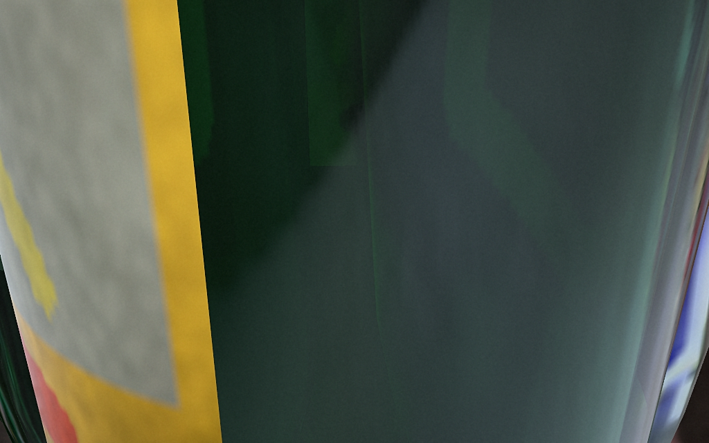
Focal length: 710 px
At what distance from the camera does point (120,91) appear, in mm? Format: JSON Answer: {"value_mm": 37}
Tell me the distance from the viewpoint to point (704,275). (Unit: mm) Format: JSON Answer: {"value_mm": 120}
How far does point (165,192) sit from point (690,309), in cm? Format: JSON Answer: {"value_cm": 10.8}
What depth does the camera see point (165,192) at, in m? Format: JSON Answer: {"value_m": 0.039}
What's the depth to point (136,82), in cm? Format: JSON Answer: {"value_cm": 3.6}
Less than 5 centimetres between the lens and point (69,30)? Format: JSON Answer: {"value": true}
